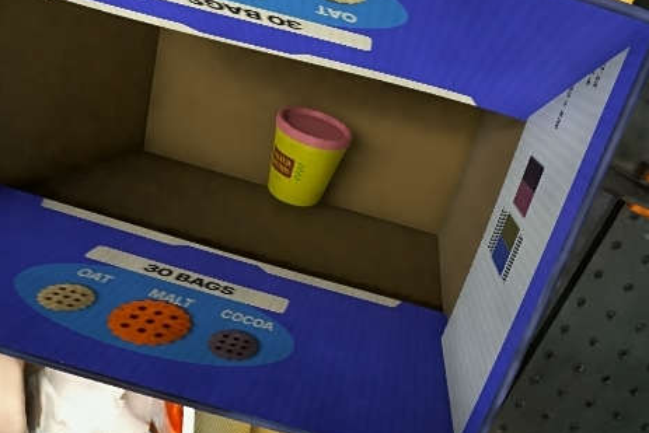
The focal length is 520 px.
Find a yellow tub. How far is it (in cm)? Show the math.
Pixel: (292, 166)
Opposite edges: (271, 161), (329, 180)
Apparent size = sqrt((329 - 271)^2 + (180 - 161)^2) = 61 px
Actual size: about 4.0 cm
Depth = focal length * actual size / apparent size = 520 * 4.0 / 61 = 34.1 cm
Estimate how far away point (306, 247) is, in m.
0.305
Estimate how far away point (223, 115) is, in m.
0.374
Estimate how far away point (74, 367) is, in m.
0.168
